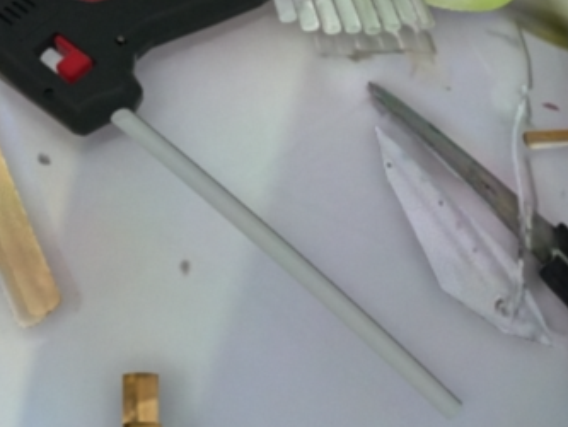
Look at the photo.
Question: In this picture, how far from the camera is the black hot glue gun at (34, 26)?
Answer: About 16.7 cm.

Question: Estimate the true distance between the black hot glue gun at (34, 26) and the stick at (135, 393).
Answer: About 12.8 cm.

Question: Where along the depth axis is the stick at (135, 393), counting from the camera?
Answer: About 13.9 cm.

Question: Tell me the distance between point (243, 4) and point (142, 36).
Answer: About 4.2 cm.

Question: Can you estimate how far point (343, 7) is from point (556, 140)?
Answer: About 10.9 cm.

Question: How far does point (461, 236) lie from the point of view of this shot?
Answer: About 19.4 cm.

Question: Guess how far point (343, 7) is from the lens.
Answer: About 21.3 cm.

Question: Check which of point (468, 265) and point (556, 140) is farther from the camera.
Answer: Point (556, 140).

